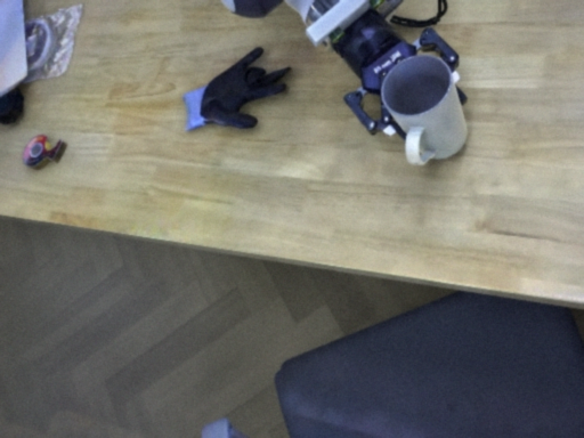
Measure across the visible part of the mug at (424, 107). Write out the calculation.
True span ≈ 7.8 cm
Endpoints: (394, 118), (458, 97)
Span in the image = √((458 - 394)² + (118 - 97)²) = 67 px
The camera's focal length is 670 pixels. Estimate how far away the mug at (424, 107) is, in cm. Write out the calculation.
Distance = focal length · true span / span in the image = 670 · 7.8 / 67 = 78.0 cm
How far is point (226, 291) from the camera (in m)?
1.769
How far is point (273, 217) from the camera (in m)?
0.972
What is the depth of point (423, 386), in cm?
102.7
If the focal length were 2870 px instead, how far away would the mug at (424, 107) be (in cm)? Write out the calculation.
Distance = focal length · true span / span in the image = 2870 · 7.8 / 67 = 334.1 cm
